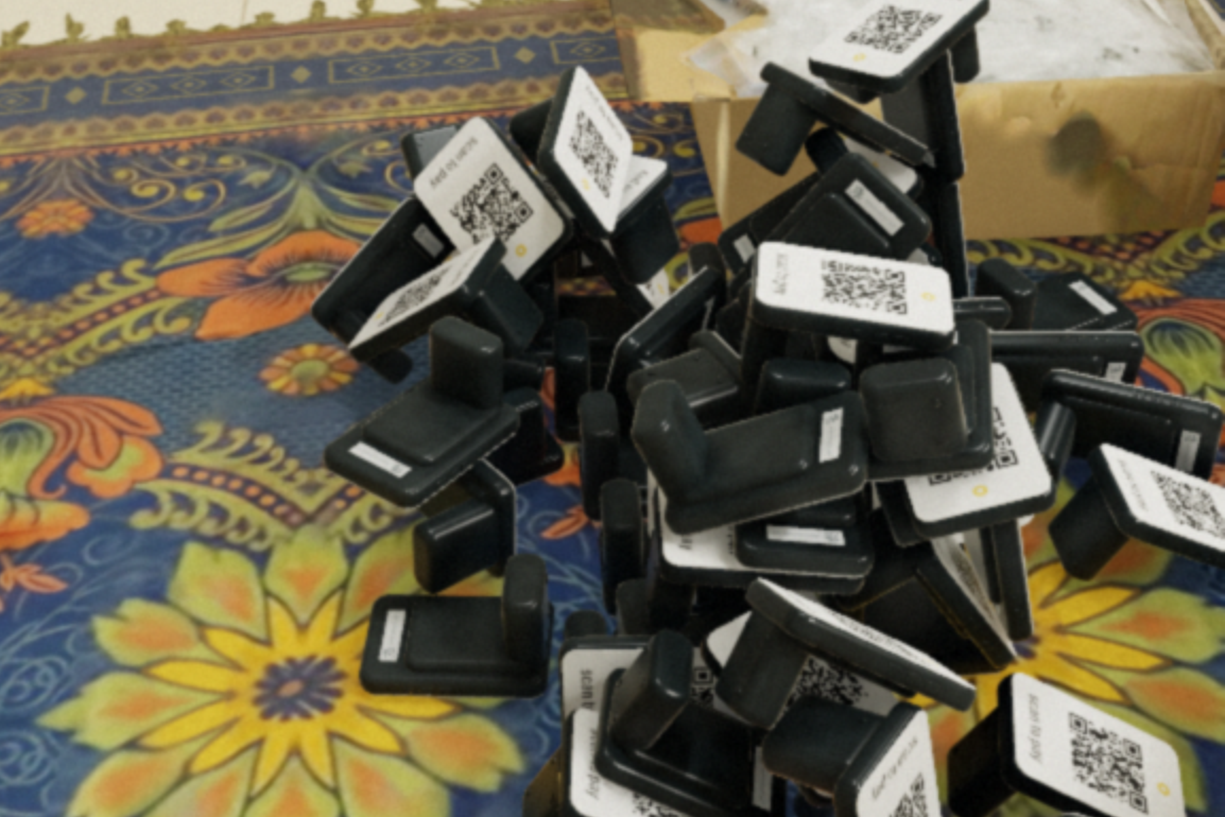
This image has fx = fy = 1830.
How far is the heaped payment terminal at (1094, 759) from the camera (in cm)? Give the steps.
Real size ≈ 16.3 cm
Endpoints: (955, 744), (1177, 769)
Apparent size = sqrt((1177 - 955)^2 + (769 - 744)^2) = 223 px
Distance = focal length * real size / apparent size = 1830 * 16.3 / 223 = 133.8 cm
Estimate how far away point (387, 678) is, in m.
1.455
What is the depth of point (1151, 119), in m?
1.816
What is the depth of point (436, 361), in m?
1.538
